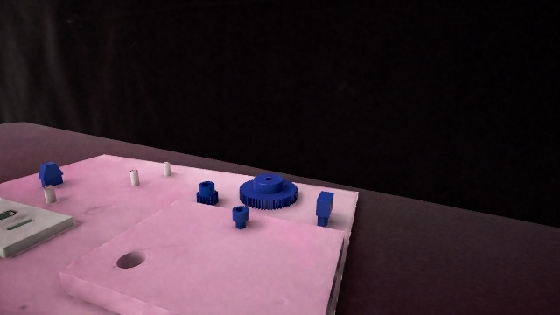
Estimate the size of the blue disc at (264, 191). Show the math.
Physical size ≈ 5.9 cm
Edges: (239, 191), (297, 191)
Size in the image = 297 - 239 = 58 px
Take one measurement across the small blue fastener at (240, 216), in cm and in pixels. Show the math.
Physical size ≈ 1.7 cm
Edges: (240, 205), (240, 229)
Size in the image = 229 - 205 = 24 px
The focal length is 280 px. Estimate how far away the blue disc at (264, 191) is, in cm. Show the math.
Depth = focal length · physical size / size in the image = 280 · 5.9 / 58 = 28.5 cm
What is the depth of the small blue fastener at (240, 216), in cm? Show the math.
Depth = focal length · physical size / size in the image = 280 · 1.7 / 24 = 19.8 cm
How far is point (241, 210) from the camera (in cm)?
20.8
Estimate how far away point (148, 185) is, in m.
0.31
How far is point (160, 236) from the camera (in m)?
0.19
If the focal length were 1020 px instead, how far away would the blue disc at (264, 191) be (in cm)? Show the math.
Depth = focal length · physical size / size in the image = 1020 · 5.9 / 58 = 103.8 cm
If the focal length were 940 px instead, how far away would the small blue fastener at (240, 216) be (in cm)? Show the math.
Depth = focal length · physical size / size in the image = 940 · 1.7 / 24 = 66.6 cm
